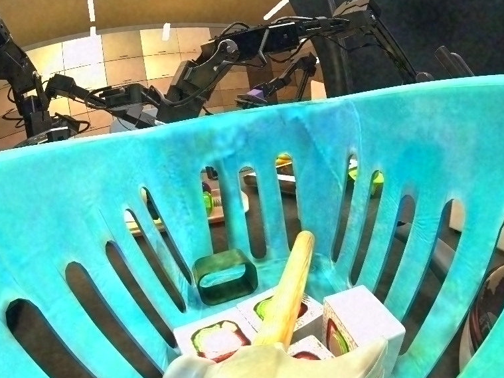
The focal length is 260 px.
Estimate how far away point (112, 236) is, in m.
0.120
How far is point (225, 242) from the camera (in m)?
0.276
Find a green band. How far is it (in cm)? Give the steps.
Position in the image: (239, 288)
Endpoints: (196, 285), (255, 267)
Size in the image = sqrt((255 - 196)^2 + (285 - 267)^2) = 62 px
Physical size: about 4.2 cm
Distance = focal length * physical size / size in the image = 260 * 4.2 / 62 = 17.6 cm
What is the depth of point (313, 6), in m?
0.844
